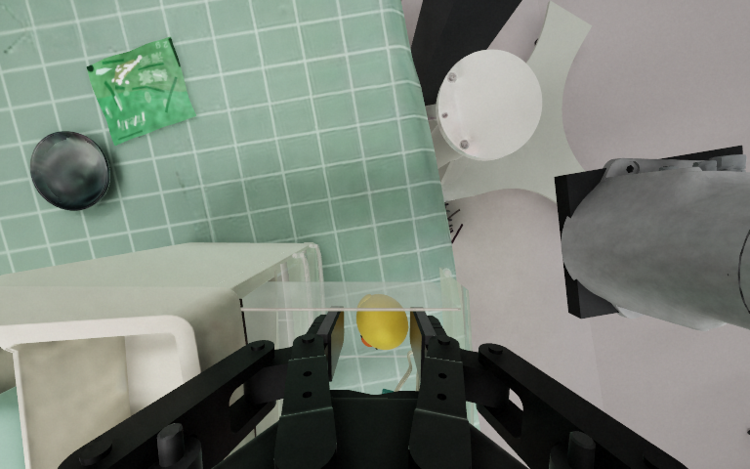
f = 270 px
(1) The green packet seen at (145, 81): still ahead of the fingertips after they advance 24 centimetres in the direction they face? Yes or no?
Solution: no
(2) Am I to the right of the green packet seen at (145, 81), meaning I should slide left? Yes or no?
Solution: yes
(3) I need the approach-axis distance from the fingertips to the spot at pixel (709, 166).
Solution: 10.6 centimetres
